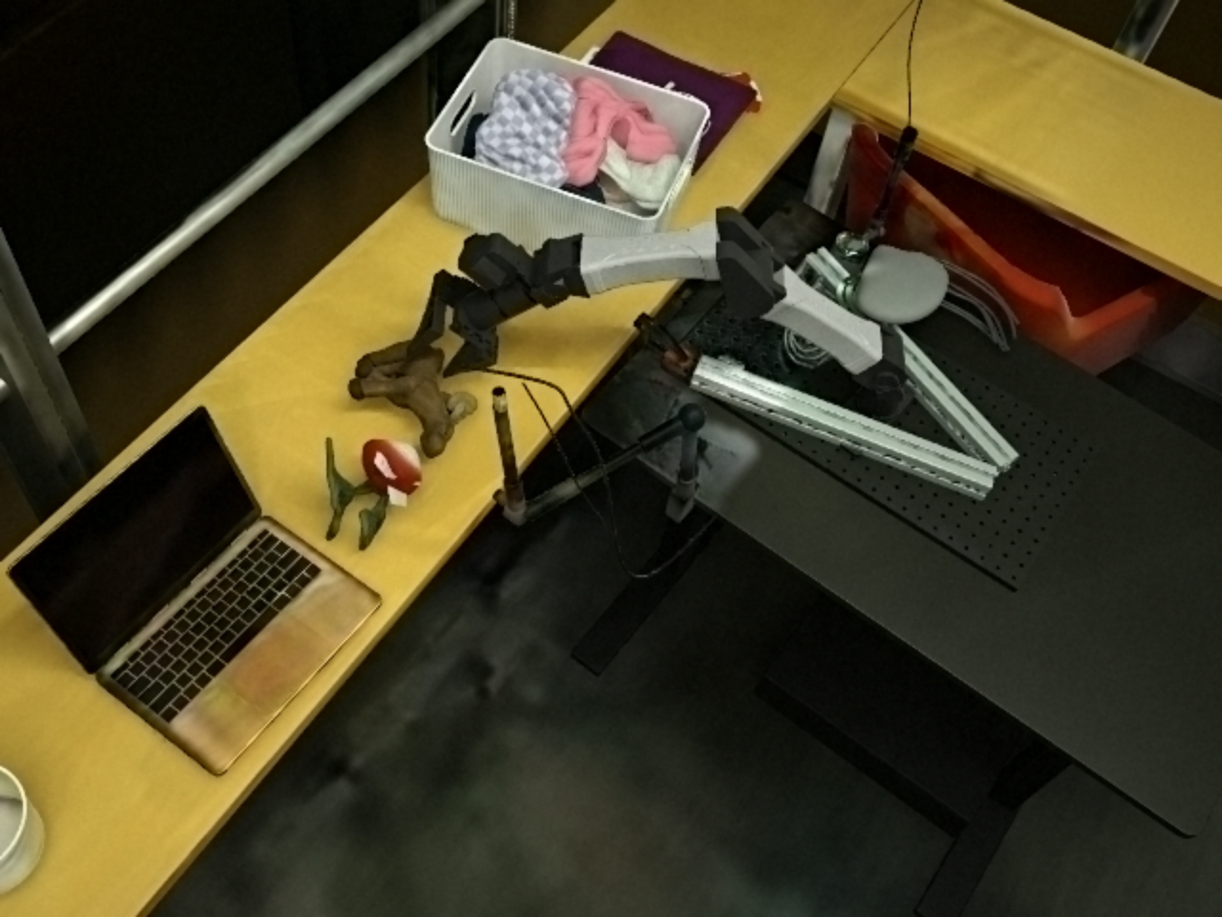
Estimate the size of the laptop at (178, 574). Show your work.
True size ≈ 34.8 cm
Opposite edges: (99, 489), (293, 699)
Apparent size = √((293 − 99)² + (699 − 489)²) = 286 px
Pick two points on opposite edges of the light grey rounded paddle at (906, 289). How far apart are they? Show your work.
True size ≈ 15.0 cm
Opposite edges: (846, 277), (942, 296)
Apparent size = √((942 − 846)² + (296 − 277)²) = 98 px
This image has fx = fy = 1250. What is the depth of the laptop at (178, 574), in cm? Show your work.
Distance from the camera = focal length × true size / apparent size = 1250 × 34.8 / 286 = 152.1 cm
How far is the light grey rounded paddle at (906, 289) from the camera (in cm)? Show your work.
Distance from the camera = focal length × true size / apparent size = 1250 × 15.0 / 98 = 191.3 cm
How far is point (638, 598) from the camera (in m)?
2.501
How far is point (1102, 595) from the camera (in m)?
1.772
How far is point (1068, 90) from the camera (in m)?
2.383
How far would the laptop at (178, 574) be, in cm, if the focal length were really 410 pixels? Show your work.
Distance from the camera = focal length × true size / apparent size = 410 × 34.8 / 286 = 49.9 cm
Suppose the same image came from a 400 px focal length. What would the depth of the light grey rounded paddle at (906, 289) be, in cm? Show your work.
Distance from the camera = focal length × true size / apparent size = 400 × 15.0 / 98 = 61.2 cm
